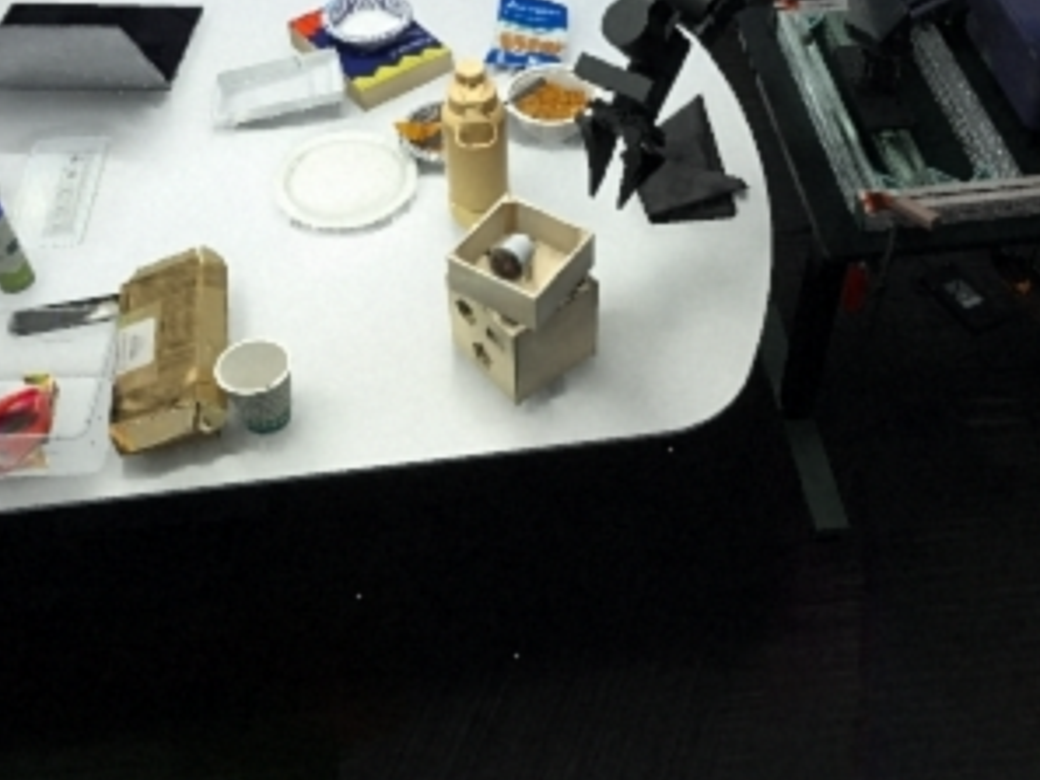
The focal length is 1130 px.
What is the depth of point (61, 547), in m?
2.16
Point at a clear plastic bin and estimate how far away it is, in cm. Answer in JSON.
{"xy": [68, 337], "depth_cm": 145.4}
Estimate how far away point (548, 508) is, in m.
2.22
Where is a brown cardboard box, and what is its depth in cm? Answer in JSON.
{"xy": [166, 299], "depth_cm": 150.0}
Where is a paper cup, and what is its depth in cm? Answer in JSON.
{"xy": [246, 362], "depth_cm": 142.6}
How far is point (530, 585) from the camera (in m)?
2.11
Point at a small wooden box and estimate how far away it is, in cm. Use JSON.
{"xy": [569, 243], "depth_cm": 143.4}
